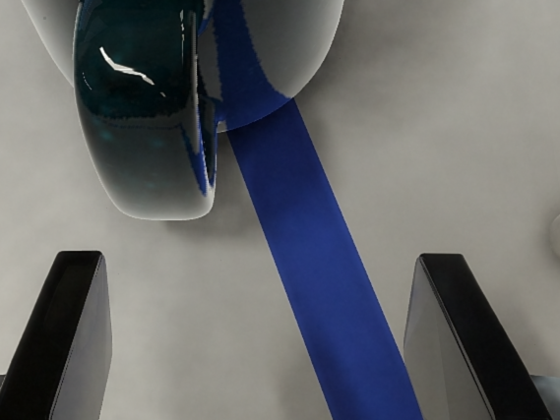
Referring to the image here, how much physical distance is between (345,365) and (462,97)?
0.091 meters

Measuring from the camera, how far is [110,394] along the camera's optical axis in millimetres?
193

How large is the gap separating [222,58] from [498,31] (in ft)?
0.343

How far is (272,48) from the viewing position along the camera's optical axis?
182mm

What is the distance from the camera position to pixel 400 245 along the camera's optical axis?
0.210m

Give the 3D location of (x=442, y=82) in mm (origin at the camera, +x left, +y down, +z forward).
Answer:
(-51, -40, 228)

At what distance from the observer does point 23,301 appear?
201 millimetres

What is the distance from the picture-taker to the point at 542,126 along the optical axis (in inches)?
8.80

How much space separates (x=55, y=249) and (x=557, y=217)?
0.145 m

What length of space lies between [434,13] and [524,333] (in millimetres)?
106

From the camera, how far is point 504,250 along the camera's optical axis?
210 millimetres

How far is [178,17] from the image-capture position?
137 mm

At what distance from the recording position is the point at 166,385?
0.194 meters

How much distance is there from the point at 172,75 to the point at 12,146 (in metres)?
0.103

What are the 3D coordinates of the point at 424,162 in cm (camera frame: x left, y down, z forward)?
(-4.3, -1.4, 21.9)

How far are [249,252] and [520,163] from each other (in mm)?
86

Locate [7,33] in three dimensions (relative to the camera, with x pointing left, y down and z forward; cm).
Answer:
(9.1, -5.9, 23.1)

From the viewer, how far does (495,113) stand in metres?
0.225
